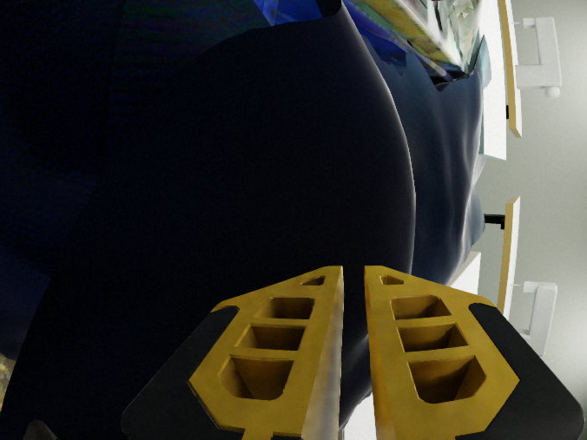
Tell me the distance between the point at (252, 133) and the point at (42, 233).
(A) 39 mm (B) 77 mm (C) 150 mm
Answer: (C) 150 mm
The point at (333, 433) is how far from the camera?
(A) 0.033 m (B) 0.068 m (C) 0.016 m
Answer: (B) 0.068 m
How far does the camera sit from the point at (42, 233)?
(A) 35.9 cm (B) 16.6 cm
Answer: (B) 16.6 cm
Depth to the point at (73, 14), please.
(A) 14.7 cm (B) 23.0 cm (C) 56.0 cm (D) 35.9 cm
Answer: (A) 14.7 cm
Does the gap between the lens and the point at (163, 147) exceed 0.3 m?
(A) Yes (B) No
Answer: (B) No
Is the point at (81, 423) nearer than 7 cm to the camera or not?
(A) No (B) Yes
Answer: (A) No
